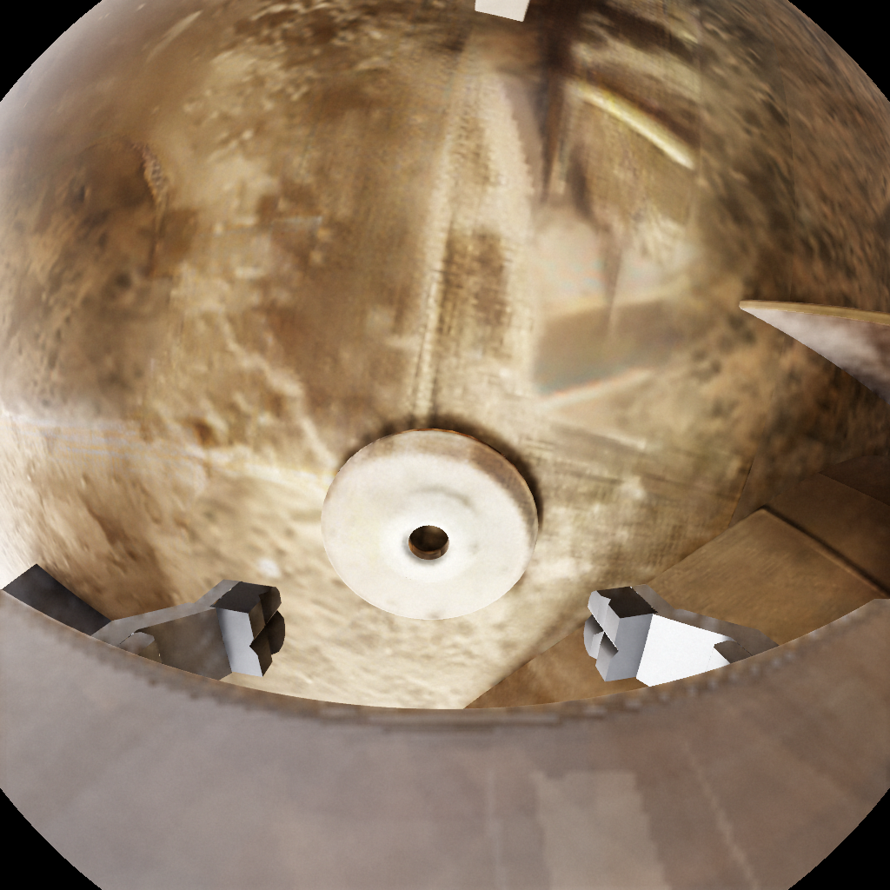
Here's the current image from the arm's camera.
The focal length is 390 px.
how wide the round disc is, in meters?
0.070 meters
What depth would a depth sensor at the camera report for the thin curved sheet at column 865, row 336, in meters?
0.060 meters
